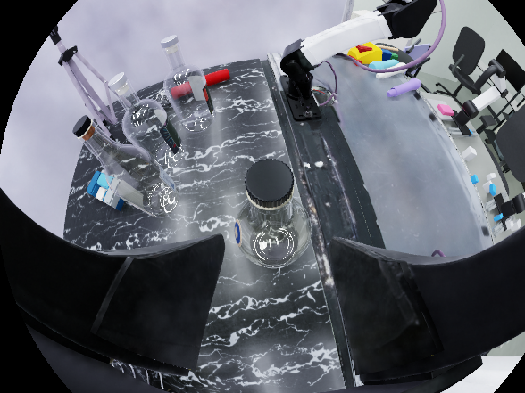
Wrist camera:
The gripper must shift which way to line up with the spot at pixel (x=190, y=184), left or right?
left
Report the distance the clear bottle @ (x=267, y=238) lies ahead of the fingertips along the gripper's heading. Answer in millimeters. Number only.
43
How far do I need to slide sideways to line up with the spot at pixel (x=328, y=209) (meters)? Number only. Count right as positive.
+0.092
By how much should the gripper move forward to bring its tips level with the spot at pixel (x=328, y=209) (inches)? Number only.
8.3
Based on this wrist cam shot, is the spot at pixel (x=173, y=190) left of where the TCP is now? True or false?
true
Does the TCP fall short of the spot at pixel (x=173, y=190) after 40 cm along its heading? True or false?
false
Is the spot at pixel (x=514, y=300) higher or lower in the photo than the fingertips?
lower
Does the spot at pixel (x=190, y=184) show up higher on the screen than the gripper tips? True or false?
true
